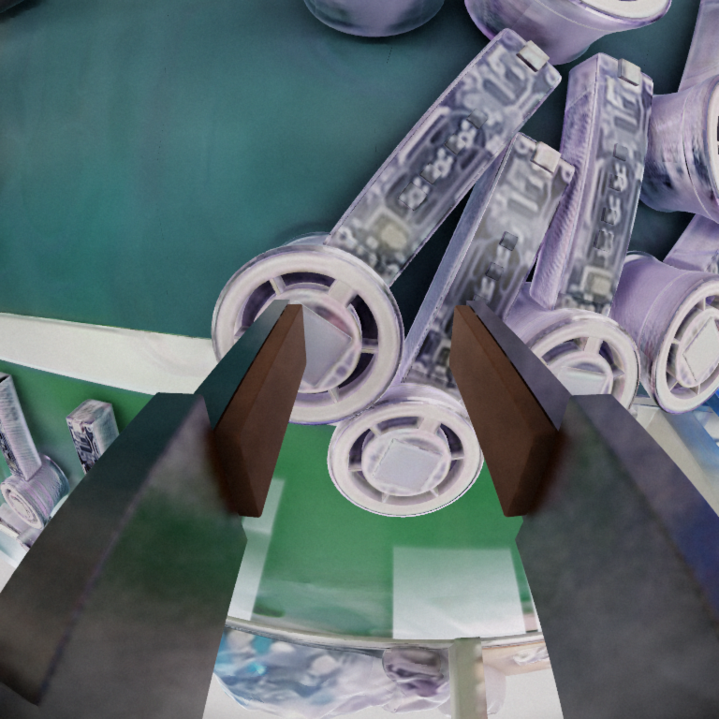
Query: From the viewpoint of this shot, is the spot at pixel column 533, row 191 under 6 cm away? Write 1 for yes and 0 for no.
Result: 0
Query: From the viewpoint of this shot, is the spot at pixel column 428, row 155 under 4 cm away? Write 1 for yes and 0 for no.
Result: 0
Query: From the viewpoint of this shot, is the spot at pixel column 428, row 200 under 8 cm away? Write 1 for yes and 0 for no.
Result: 0
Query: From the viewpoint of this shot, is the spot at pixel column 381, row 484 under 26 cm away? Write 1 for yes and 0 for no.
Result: 1
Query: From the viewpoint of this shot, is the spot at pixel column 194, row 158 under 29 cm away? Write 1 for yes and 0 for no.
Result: 1
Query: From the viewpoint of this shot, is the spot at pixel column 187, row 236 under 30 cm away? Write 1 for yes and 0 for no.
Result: 1
